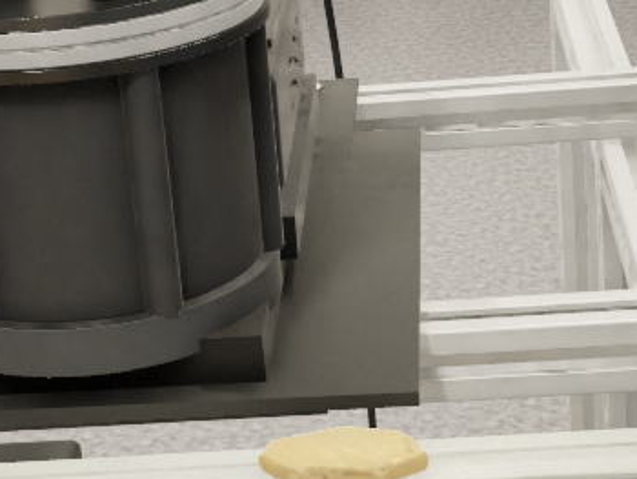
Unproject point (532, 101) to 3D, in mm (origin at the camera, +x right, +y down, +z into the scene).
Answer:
(74, -48, 641)

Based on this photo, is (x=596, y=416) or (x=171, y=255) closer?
(x=171, y=255)

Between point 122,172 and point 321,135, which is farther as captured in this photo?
point 321,135

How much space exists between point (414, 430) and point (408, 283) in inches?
48.53

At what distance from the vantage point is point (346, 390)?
16.67 inches

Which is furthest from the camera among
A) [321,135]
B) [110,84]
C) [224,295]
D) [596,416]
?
[596,416]

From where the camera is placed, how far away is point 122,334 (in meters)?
0.419

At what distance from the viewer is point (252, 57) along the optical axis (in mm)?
435

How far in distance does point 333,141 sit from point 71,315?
19.4 cm

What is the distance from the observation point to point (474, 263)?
6.748 ft

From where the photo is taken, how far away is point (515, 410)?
67.75 inches

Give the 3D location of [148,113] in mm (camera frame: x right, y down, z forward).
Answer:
(-37, -27, 403)

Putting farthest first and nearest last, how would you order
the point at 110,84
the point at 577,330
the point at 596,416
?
the point at 596,416, the point at 577,330, the point at 110,84

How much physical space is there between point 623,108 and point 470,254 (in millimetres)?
1438

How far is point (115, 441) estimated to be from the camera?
1.732 m

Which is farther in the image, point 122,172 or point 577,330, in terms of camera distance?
point 577,330

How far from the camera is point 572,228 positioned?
931 millimetres

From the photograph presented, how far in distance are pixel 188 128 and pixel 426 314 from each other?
93 millimetres

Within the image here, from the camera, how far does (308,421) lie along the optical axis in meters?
1.736

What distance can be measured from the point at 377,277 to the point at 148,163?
0.099 meters

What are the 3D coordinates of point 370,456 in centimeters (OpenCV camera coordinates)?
(1.1, 4.6, 39.4)

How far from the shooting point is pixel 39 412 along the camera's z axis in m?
0.427

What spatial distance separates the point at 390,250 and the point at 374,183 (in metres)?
0.057
